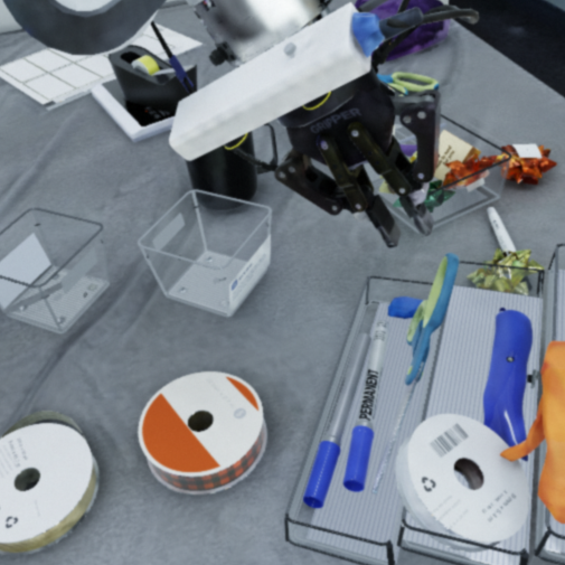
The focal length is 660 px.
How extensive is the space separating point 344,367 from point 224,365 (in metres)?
0.11

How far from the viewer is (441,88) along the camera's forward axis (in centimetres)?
95.8

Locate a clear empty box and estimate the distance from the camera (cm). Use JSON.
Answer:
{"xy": [215, 260], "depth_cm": 70.7}

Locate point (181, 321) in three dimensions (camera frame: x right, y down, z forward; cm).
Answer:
(-9.9, 3.8, 64.9)

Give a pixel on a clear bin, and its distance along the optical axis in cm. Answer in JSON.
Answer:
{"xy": [34, 283], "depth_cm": 70.3}

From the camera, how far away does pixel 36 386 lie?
0.60 metres

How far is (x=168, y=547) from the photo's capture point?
18.92 inches

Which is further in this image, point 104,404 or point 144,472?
point 104,404

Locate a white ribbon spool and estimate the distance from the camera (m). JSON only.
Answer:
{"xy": [441, 436], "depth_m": 0.430}

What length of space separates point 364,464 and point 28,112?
2.687 feet

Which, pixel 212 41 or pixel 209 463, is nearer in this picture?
pixel 209 463

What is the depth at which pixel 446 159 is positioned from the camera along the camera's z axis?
0.76 meters

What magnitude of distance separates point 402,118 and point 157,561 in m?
0.35

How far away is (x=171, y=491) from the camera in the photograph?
1.684 ft

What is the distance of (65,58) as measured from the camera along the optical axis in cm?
116.7

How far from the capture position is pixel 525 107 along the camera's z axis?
2.937 feet

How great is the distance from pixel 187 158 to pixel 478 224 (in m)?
0.41

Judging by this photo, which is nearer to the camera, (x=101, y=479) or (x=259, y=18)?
(x=259, y=18)

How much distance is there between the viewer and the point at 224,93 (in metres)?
0.38

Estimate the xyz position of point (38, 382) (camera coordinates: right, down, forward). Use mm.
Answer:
(-225, 92, 607)
